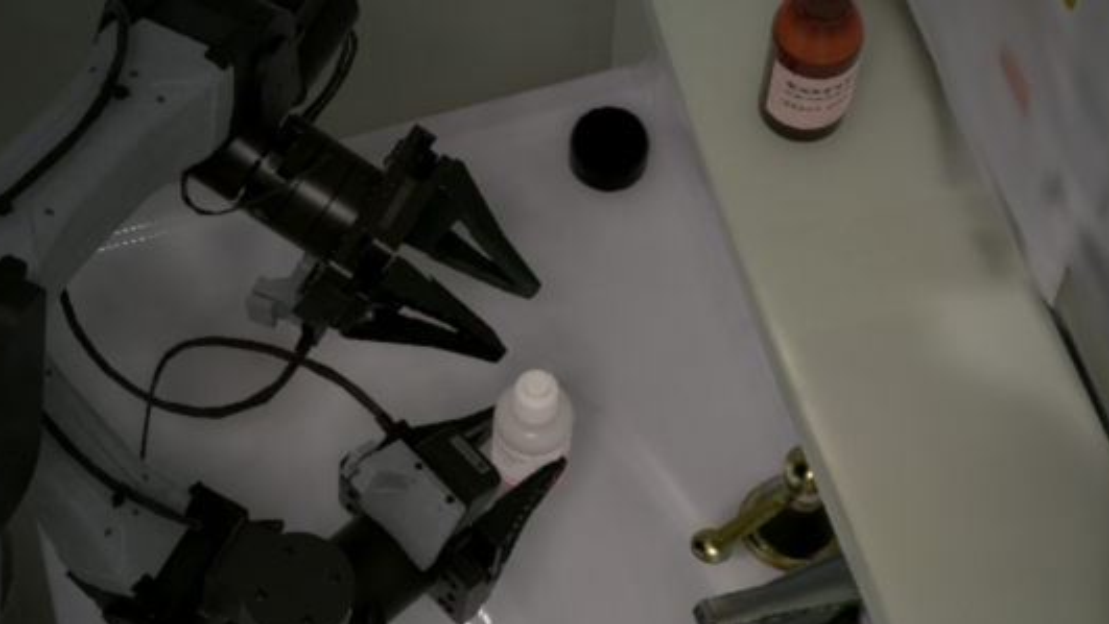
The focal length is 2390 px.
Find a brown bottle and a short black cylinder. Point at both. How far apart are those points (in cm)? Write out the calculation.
Brown bottle: pixel (823, 38), depth ≈ 106.5 cm
Short black cylinder: pixel (619, 142), depth ≈ 151.8 cm
Offset in the image plane ≈ 9.6 cm
Depth offset = 151.8 − 106.5 = 45.3 cm
Distance = √(offset in the image plane² + depth offset²) = √(9.6² + 45.3²) = 46.3 cm
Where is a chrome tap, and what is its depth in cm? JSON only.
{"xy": [811, 602], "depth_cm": 118.1}
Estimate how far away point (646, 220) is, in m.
1.503
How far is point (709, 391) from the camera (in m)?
1.456
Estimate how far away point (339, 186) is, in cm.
119.5
